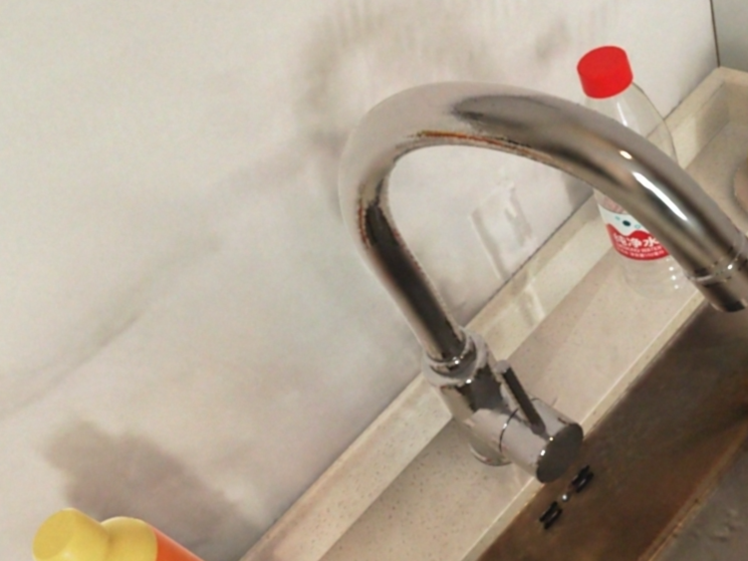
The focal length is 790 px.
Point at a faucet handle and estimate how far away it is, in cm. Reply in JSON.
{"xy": [549, 434], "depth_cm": 47.5}
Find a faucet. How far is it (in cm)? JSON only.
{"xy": [511, 131], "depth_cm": 29.1}
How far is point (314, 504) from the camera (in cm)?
54.5
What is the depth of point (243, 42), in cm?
39.5
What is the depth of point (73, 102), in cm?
35.5
